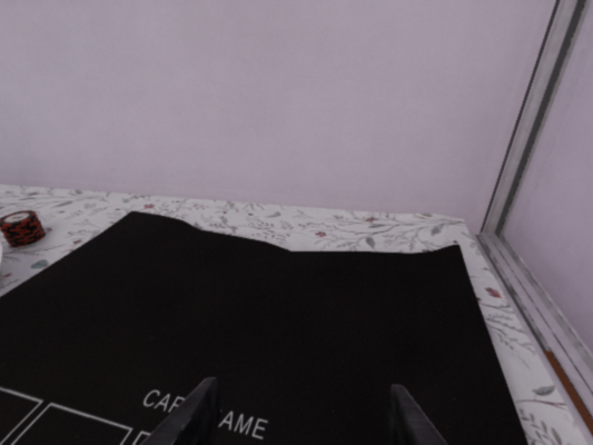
Give the depth of the surface at <61, 437> relative to the camera. I need it in inches. Digits only.
8.4
For the log: distance between the surface at <452, 256> and the surface at <127, 282> in inches? Digits only.
14.4
Does the surface at <213, 413> or the surface at <282, 429> sit farther from the camera?
surface at <282, 429>
Could you tell me how far apart the surface at <506, 274> and the surface at <316, 288> really are in inches? Digits only.
9.2
Next, the distance between the surface at <213, 413> and the surface at <61, 437>. I need it in inches. Digits only.
7.9
